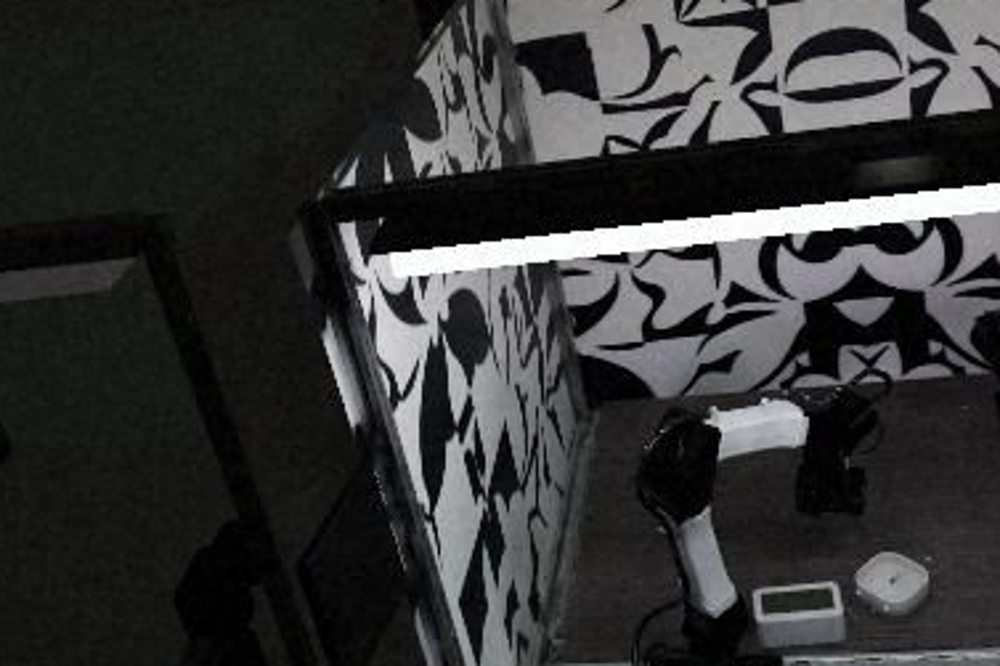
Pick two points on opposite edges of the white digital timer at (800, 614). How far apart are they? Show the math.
True size ~ 13.0 cm
Edges: (756, 619), (842, 611)
Size in the image = sqrt((842 - 756)**2 + (619 - 611)**2) = 86 px
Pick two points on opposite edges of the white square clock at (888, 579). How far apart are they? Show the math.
True size ~ 9.7 cm
Edges: (870, 561), (916, 607)
Size in the image = sqrt((916 - 870)**2 + (607 - 561)**2) = 65 px
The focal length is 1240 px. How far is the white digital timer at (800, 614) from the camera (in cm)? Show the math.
Depth = focal length * true size / size in the image = 1240 * 13.0 / 86 = 187.4 cm
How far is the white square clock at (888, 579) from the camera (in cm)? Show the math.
Depth = focal length * true size / size in the image = 1240 * 9.7 / 65 = 185.0 cm
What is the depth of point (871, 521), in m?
2.112
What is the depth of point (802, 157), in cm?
120.6
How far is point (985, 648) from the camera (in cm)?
182.1
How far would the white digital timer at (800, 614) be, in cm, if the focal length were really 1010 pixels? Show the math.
Depth = focal length * true size / size in the image = 1010 * 13.0 / 86 = 152.7 cm
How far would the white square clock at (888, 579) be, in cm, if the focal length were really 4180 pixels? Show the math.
Depth = focal length * true size / size in the image = 4180 * 9.7 / 65 = 623.8 cm
